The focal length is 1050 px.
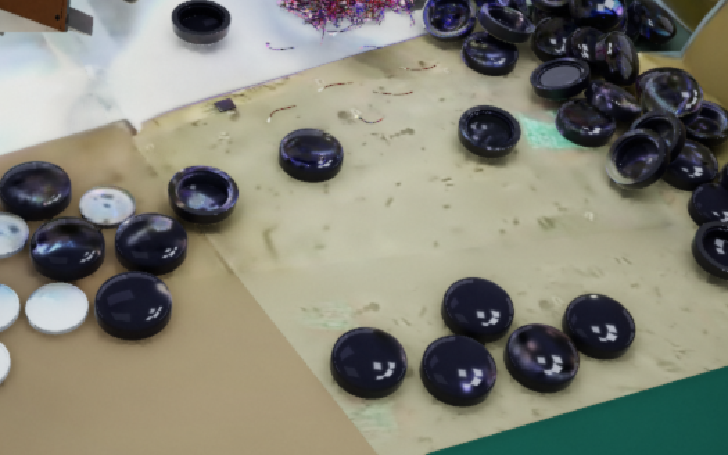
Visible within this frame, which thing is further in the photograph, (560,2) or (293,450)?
(560,2)

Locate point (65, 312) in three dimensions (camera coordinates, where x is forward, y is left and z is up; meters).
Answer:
(0.854, 0.244, -0.070)

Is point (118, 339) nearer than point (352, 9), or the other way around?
point (118, 339)

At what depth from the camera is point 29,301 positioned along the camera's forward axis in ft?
2.809

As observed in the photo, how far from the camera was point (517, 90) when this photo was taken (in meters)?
1.144

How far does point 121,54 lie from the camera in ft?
3.572

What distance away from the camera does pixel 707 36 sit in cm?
118.0

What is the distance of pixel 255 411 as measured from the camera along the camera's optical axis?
0.827 metres

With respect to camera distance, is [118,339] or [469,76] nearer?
[118,339]

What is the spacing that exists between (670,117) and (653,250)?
0.148 meters

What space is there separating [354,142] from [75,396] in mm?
388

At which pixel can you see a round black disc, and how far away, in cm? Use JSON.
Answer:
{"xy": [29, 183], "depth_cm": 92.1}

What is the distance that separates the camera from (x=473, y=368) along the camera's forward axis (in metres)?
0.860

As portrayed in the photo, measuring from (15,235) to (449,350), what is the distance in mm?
385

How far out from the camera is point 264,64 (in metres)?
1.112

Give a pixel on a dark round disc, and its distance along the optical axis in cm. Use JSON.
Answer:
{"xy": [361, 354], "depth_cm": 85.2}

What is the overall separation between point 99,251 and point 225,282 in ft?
0.362

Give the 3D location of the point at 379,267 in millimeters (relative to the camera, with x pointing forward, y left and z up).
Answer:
(946, -14, -36)

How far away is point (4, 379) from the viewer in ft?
2.662
